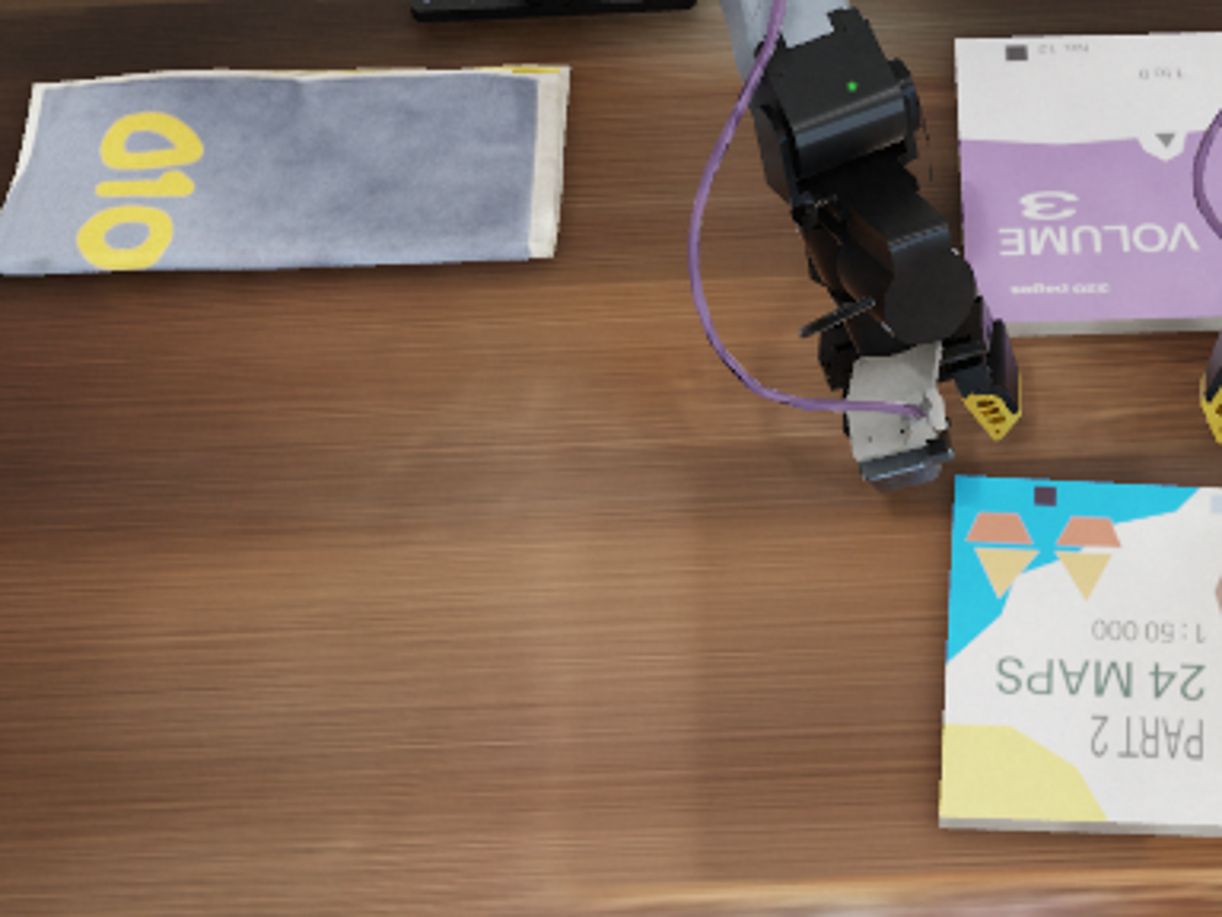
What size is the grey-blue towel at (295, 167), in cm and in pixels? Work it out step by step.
Physical span ≈ 36.7 cm
Edge pixels: (16, 174), (562, 162)
Span in the image = √((562 - 16)² + (174 - 162)²) = 546 px
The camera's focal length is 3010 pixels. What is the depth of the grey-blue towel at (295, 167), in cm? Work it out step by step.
Depth = focal length × physical span / span in the image = 3010 × 36.7 / 546 = 202.3 cm
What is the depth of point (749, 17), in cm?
164.7
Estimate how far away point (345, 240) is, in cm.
194.5
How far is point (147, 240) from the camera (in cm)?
195.5
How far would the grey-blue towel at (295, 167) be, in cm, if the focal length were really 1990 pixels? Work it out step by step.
Depth = focal length × physical span / span in the image = 1990 × 36.7 / 546 = 133.8 cm
